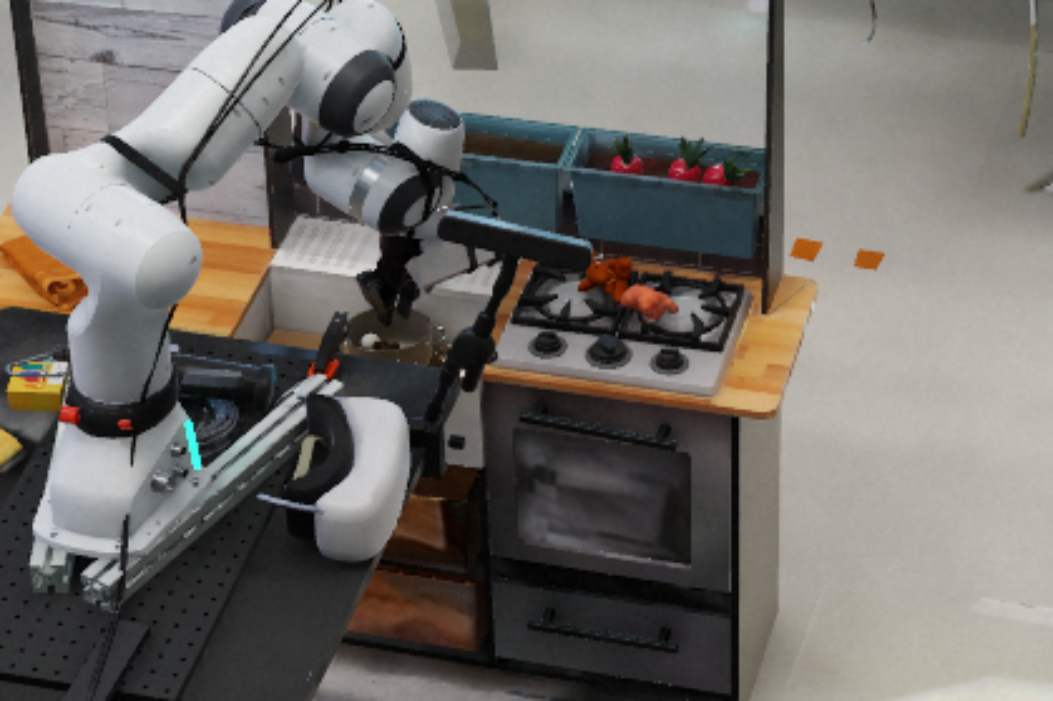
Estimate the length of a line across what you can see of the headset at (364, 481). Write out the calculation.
Actual size ≈ 13.0 cm
Opposite edges: (299, 455), (404, 497)
Size in pixels = √((404 - 299)² + (497 - 455)²) = 113 px
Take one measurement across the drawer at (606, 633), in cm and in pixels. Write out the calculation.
Actual size ≈ 32.8 cm
Opposite edges: (492, 615), (731, 654)
Size in pixels = √((731 - 492)² + (654 - 615)²) = 242 px
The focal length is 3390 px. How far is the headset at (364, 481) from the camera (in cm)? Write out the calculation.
Distance from the camera = focal length × actual size / size in pixels = 3390 × 13.0 / 113 = 390.0 cm
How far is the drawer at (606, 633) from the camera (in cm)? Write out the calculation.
Distance from the camera = focal length × actual size / size in pixels = 3390 × 32.8 / 242 = 459.5 cm
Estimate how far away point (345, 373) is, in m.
4.09
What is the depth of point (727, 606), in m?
4.46
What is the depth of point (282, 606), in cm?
375.3
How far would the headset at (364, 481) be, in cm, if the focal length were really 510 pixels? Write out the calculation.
Distance from the camera = focal length × actual size / size in pixels = 510 × 13.0 / 113 = 58.7 cm
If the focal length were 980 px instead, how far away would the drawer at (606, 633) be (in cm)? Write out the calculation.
Distance from the camera = focal length × actual size / size in pixels = 980 × 32.8 / 242 = 132.8 cm
